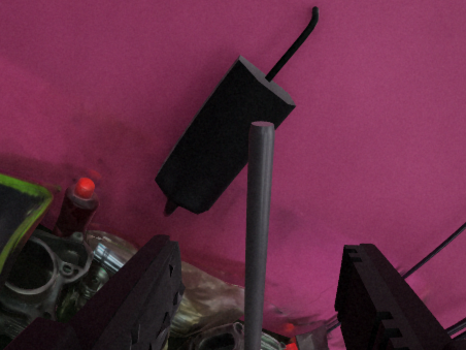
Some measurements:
Q: Give the sideways, vertical and forward/back distances from the fingertips to the point at 321,344. Report lengths in millimeters.
A: 83 mm to the right; 308 mm down; 311 mm forward.
Q: For the next grasp on the black rectangular box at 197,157, shift left or shift right?
A: Left.
Q: In order to align with the red capped bottle @ 77,217, should the arm translate left or right?
A: Left.
Q: Along the gripper's forward direction, how far do the fingertips have left to the black rectangular box? Report lengths in millimeters.
A: 188 mm.
Q: Measured only along the gripper's pointing direction, how far away from the fingertips is the red capped bottle @ 77,217? Report lengths in millimeters.
A: 205 mm.
